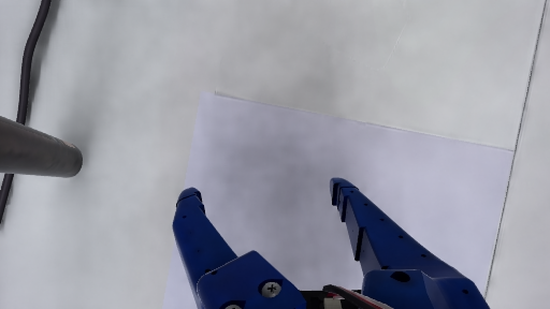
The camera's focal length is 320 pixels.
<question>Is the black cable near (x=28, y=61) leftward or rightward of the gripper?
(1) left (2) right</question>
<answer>1</answer>
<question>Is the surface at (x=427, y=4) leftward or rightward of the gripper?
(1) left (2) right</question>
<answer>2</answer>
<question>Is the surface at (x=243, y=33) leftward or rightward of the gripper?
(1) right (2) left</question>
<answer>2</answer>
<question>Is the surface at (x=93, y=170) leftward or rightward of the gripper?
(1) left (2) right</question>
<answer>1</answer>
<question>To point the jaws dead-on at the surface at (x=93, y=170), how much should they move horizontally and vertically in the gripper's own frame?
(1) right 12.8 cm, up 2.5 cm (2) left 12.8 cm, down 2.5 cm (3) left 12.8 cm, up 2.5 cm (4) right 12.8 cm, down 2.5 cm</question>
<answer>2</answer>
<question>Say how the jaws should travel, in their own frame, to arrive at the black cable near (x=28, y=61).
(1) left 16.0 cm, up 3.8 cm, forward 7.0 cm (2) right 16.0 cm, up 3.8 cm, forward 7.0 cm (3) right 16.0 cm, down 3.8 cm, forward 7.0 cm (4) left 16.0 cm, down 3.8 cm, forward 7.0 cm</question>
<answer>1</answer>
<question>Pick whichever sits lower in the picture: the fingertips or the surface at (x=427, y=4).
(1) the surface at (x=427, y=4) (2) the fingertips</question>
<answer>2</answer>
